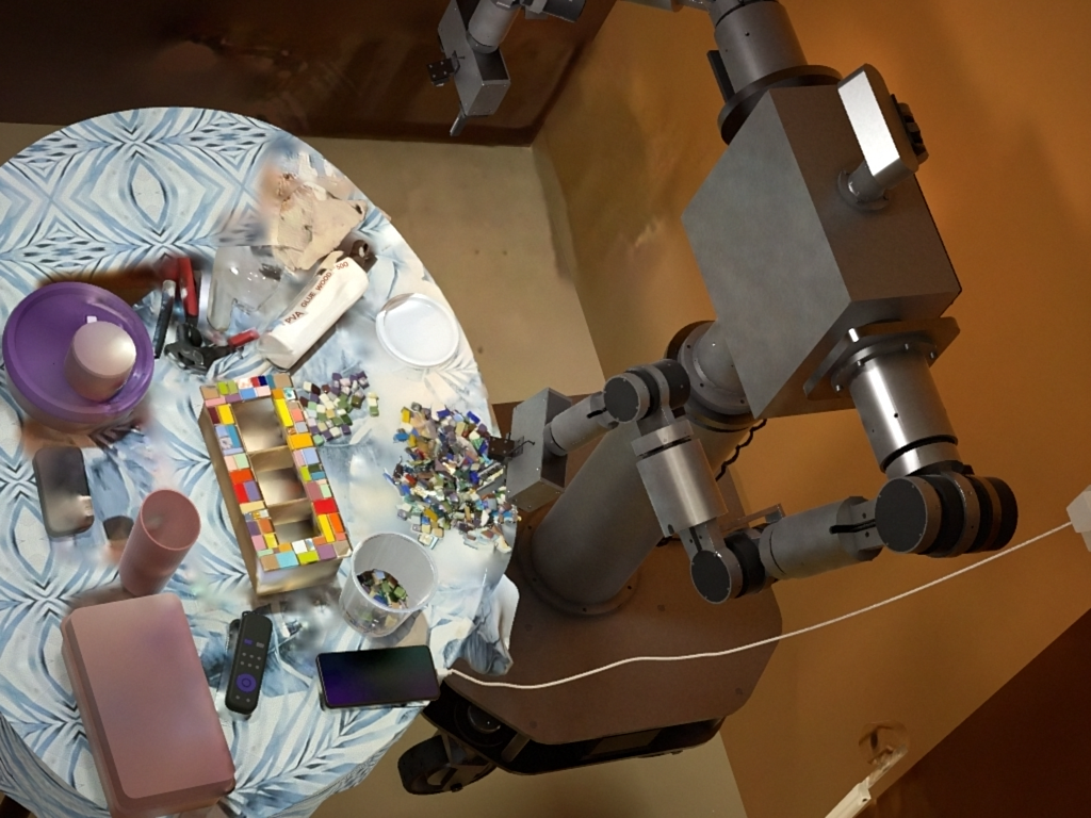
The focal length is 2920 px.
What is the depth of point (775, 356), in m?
3.74
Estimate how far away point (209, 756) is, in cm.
358.8
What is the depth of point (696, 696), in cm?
445.1
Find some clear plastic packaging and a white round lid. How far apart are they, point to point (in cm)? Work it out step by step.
Clear plastic packaging: pixel (263, 274), depth ≈ 406.6 cm
White round lid: pixel (400, 332), depth ≈ 410.2 cm
Gap in the image plane ≈ 20.4 cm
Depth gap = 410.2 − 406.6 = 3.6 cm
Total distance = √(gap in the image plane² + depth gap²) = √(20.4² + 3.6²) = 20.7 cm
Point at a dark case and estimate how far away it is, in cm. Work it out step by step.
Pixel: (57, 493)
Opposite edges: (54, 446), (72, 535)
Span in the image = √((72 − 54)² + (535 − 446)²) = 91 px
Real span ≈ 12.4 cm
Distance from the camera = focal length × real span ÷ span in the image = 2920 × 12.4 ÷ 91 = 397.9 cm
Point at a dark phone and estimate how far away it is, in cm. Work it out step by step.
Pixel: (385, 674)
Opposite edges: (319, 681), (435, 671)
Span in the image = √((435 − 319)² + (681 − 671)²) = 116 px
Real span ≈ 16.0 cm
Distance from the camera = focal length × real span ÷ span in the image = 2920 × 16.0 ÷ 116 = 402.8 cm
